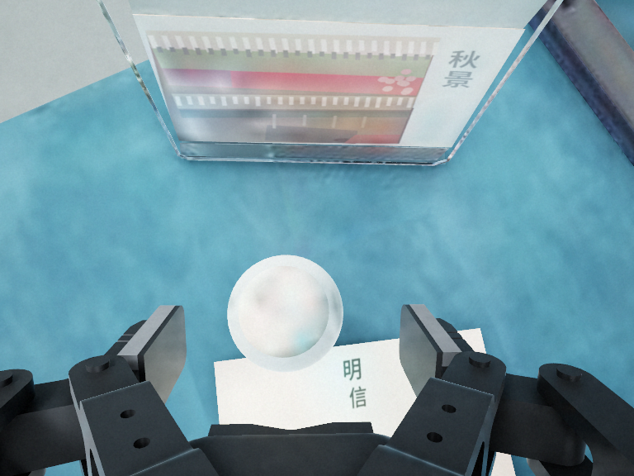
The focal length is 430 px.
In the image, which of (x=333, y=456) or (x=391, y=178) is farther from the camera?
(x=391, y=178)

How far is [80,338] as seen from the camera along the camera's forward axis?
0.218m

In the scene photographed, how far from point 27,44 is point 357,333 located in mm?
1185

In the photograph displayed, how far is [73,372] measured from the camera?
0.317 ft

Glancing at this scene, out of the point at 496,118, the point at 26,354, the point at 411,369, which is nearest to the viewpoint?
the point at 411,369

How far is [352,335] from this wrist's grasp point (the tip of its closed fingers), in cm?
8.3

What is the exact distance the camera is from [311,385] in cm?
21.7

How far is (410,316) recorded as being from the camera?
0.135 metres

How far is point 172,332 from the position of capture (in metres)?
0.130

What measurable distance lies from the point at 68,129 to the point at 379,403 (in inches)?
8.82

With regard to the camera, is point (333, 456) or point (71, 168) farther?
point (71, 168)

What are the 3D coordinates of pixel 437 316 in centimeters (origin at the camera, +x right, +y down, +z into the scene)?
(6.4, 4.2, 22.9)

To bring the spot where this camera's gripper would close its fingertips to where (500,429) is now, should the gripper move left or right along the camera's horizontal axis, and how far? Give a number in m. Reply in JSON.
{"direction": "right", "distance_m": 0.050}

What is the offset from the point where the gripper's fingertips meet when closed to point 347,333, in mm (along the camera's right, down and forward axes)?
(24, 19, 76)

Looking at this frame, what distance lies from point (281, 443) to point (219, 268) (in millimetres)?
160

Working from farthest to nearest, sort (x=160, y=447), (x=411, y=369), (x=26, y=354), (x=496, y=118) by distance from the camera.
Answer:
1. (x=496, y=118)
2. (x=26, y=354)
3. (x=411, y=369)
4. (x=160, y=447)

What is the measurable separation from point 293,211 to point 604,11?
236 millimetres

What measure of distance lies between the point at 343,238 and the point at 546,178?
0.407 ft

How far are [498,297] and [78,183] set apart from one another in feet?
0.776

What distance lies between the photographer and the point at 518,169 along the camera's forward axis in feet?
0.811

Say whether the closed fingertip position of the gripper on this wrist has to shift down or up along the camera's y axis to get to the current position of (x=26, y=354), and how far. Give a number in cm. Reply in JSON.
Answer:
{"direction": "down", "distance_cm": 2.7}

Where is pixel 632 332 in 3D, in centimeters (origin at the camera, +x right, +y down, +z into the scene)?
(17.1, 5.1, 23.3)

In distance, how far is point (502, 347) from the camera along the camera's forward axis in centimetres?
22.8

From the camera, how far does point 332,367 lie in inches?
8.62

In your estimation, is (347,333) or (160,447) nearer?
(160,447)

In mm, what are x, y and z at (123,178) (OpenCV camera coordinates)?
(-106, -32, 235)

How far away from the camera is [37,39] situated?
102.6cm
